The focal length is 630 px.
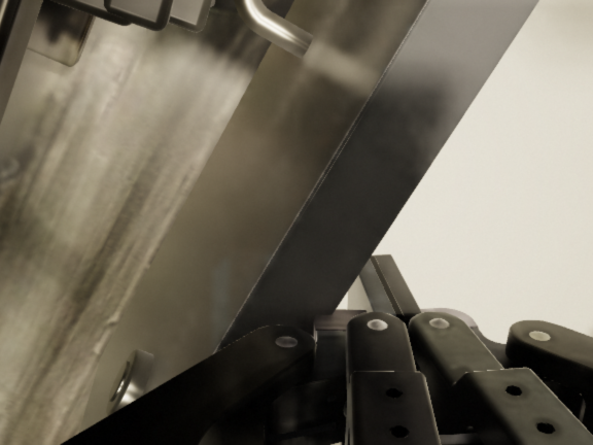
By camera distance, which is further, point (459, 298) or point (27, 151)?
point (27, 151)

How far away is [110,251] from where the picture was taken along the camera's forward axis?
37.97 inches

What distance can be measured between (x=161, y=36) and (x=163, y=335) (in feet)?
2.372

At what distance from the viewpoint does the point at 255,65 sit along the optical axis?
0.880 m

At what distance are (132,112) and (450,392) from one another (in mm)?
841

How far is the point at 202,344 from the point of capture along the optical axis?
0.152 m

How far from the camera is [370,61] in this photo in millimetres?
131

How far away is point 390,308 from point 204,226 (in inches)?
4.07

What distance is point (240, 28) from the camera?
85.8 cm

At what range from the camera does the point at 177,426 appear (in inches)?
3.70

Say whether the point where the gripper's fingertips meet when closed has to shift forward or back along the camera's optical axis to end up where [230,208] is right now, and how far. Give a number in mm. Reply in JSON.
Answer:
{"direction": "forward", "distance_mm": 24}

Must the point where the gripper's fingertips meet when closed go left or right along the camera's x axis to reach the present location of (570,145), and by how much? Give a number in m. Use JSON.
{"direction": "right", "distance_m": 0.106}

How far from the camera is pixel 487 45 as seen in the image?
0.120 metres

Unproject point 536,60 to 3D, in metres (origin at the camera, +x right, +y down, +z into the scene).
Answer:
(0.103, -0.069, 0.269)

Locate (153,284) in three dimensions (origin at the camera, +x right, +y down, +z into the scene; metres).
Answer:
(-0.061, 0.026, 0.270)

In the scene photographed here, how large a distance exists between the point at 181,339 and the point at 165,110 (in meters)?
0.756

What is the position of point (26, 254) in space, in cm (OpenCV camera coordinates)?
(-40.2, 4.8, 95.1)

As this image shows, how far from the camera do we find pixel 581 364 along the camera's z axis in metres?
0.111

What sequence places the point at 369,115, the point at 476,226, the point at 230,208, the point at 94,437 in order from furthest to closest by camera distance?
the point at 476,226
the point at 230,208
the point at 369,115
the point at 94,437

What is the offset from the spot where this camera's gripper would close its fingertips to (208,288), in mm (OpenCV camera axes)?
(-43, 1, 2)

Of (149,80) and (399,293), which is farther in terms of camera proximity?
(149,80)

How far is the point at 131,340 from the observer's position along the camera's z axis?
0.846ft

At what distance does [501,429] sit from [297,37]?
0.458 ft

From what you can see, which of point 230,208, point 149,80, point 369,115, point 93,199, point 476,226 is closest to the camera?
point 369,115

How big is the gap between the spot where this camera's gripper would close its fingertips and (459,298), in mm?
155

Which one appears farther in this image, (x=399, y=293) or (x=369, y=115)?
(x=399, y=293)

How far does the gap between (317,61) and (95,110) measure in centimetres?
76.6
